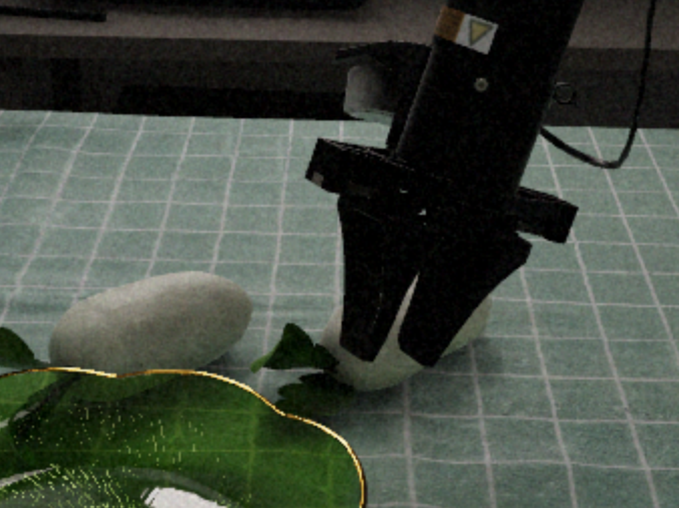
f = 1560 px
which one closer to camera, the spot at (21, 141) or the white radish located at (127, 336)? The white radish located at (127, 336)
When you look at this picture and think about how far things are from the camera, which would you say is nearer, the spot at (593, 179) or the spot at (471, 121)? The spot at (471, 121)
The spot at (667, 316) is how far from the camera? Approx. 93.9 cm
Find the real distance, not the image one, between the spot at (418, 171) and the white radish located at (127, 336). Approx. 21.4 cm
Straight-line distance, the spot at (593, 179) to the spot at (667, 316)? Approx. 22.3 cm
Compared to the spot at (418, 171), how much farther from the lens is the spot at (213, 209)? Approx. 40.3 cm
